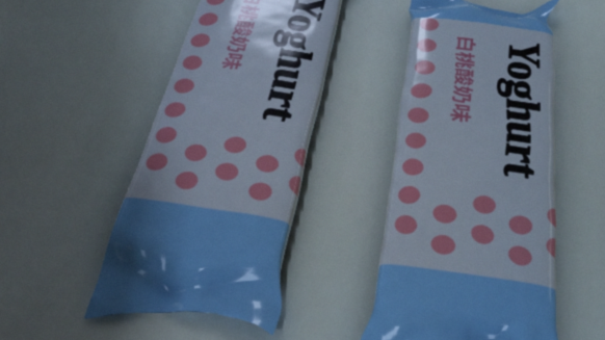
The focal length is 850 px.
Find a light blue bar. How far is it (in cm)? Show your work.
Position in the image: (190, 168)
Edges: (153, 121), (306, 157)
Size in the image = √((306 - 153)² + (157 - 121)²) = 157 px
Real size ≈ 4.5 cm
Depth = focal length · real size / size in the image = 850 · 4.5 / 157 = 24.4 cm
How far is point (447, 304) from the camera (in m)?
0.208
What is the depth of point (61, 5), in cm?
27.9
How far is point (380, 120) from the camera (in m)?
0.255
